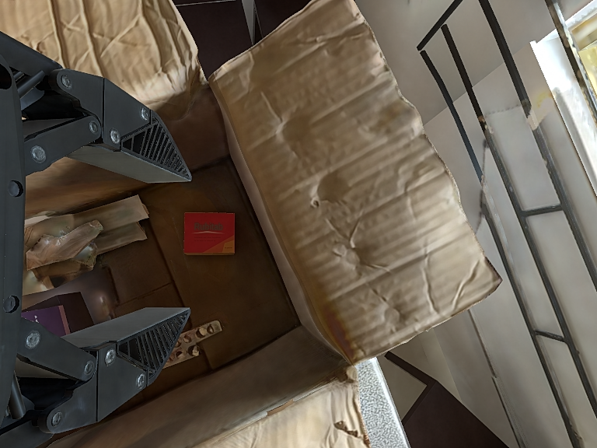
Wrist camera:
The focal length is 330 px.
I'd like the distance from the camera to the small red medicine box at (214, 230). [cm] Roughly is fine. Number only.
45

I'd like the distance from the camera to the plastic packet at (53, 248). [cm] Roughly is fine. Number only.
42

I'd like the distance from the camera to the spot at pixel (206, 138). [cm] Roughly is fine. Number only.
40

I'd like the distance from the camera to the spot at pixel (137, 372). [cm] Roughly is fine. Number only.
13

